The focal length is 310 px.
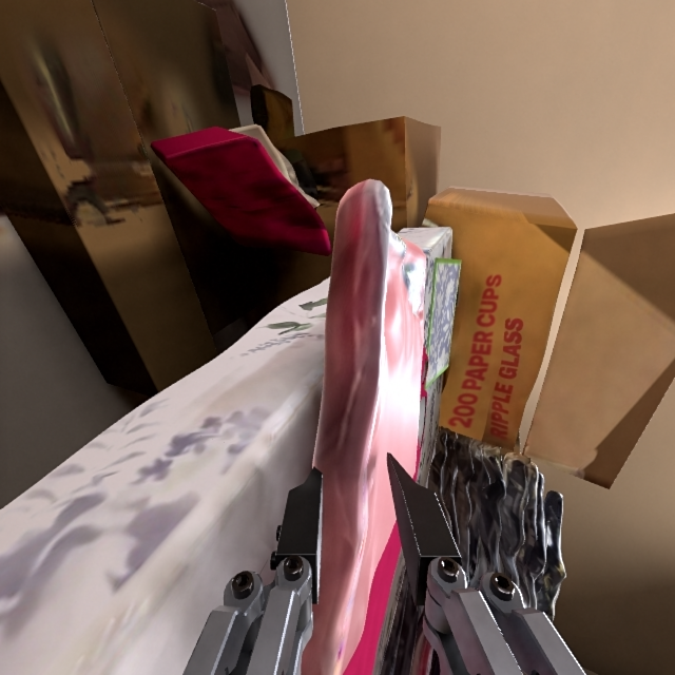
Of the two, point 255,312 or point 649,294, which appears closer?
point 649,294

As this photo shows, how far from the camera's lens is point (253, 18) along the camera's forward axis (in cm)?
98.6

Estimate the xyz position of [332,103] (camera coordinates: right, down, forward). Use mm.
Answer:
(-18, -909, 1202)

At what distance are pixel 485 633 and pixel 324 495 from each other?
0.232 feet

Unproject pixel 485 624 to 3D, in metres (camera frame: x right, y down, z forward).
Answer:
(0.032, 0.063, 0.067)

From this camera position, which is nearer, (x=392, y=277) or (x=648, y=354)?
(x=392, y=277)

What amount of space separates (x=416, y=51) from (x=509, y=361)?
107.8cm

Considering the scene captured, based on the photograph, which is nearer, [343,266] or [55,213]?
[343,266]

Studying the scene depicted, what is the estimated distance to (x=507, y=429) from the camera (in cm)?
67.9

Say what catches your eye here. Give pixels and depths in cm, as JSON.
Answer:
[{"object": "green bordered blue floral notebook", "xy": [450, 283], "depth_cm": 53.9}, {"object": "crimson cloth", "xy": [255, 216], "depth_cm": 49.0}, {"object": "brown cardboard box", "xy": [590, 393], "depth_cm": 55.4}]

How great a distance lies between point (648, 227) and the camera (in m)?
0.46

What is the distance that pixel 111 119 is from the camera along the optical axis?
49.5 centimetres

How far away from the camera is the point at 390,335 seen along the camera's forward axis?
0.18 metres

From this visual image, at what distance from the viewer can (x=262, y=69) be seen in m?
1.04

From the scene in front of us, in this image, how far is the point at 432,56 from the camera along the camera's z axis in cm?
101.2

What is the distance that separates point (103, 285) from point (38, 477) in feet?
1.45

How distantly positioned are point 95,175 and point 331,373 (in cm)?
58.7

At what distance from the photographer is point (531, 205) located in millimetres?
689
